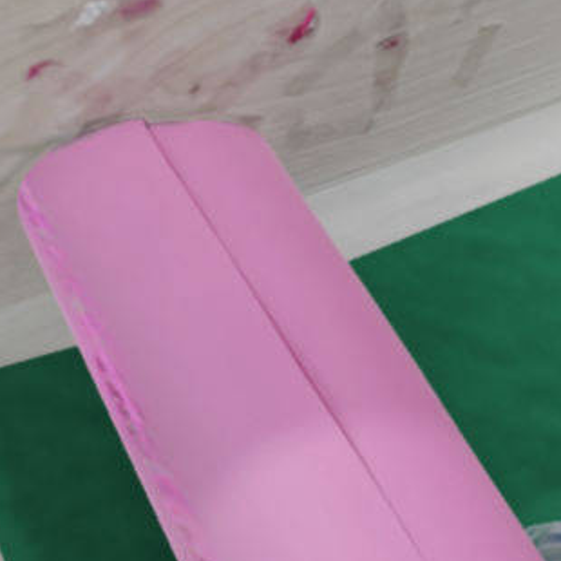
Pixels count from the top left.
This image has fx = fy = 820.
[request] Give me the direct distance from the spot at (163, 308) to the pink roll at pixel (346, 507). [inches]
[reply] 3.7
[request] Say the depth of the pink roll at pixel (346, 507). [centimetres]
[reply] 26.3
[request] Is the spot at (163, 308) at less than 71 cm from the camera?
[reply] Yes
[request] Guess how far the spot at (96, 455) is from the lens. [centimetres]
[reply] 39.0
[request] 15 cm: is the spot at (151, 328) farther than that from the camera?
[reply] Yes
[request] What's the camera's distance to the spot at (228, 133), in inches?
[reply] 13.8
